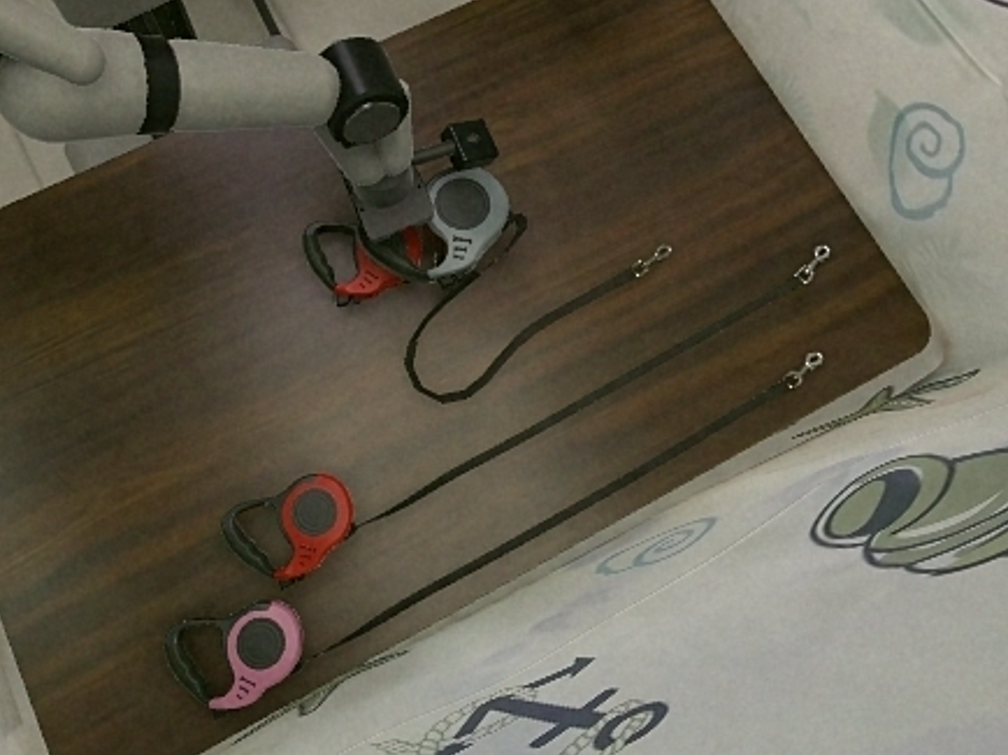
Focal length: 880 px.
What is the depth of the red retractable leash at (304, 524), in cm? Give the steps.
True size ≈ 11.9 cm
Endpoints: (239, 558), (351, 501)
Size in pixels = √((351 − 239)² + (558 − 501)²) = 126 px
Depth = focal length × true size ÷ size in pixels = 880 × 11.9 ÷ 126 = 83.1 cm
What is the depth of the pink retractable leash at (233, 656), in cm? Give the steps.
True size ≈ 12.1 cm
Endpoints: (176, 678), (301, 632)
Size in pixels = √((301 − 176)² + (678 − 632)²) = 133 px
Depth = focal length × true size ÷ size in pixels = 880 × 12.1 ÷ 133 = 80.1 cm
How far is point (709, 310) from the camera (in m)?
0.956
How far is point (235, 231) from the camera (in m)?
0.969
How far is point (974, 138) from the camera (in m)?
0.807
